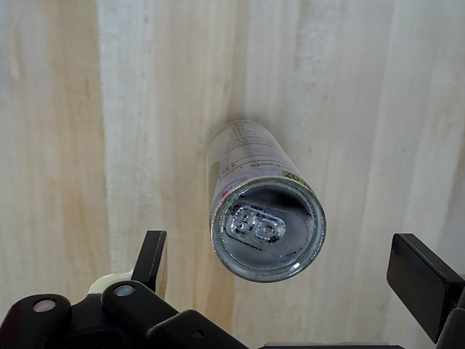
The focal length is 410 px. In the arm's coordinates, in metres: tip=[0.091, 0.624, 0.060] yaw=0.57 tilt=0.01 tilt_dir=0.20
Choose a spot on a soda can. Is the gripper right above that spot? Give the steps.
Soda can: pixel (252, 229)
Going straight down, the gripper lands at: (268, 224)
Error right in the picture ≈ -0.007 m
Error up in the picture ≈ -0.002 m
Picture right, in the arm's axes = (cos(yaw), sin(yaw)) = (cos(0.57), sin(0.57)) = (0.842, 0.540)
Picture up, in the arm's axes = (-sin(yaw), cos(yaw)) = (-0.540, 0.842)
Move = error right · picture right + error up · picture up = -0.007 · (0.842, 0.540) + (-0.002) · (-0.540, 0.842) = (-0.005, -0.005) m
New position = tip + move = (0.091, 0.624) + (-0.005, -0.005) = (0.086, 0.619) m
Distance to move = √((-0.005)² + (-0.005)²) = 0.007 m
Lined up (within 0.02 m)? 0.007 < 0.02, so yes
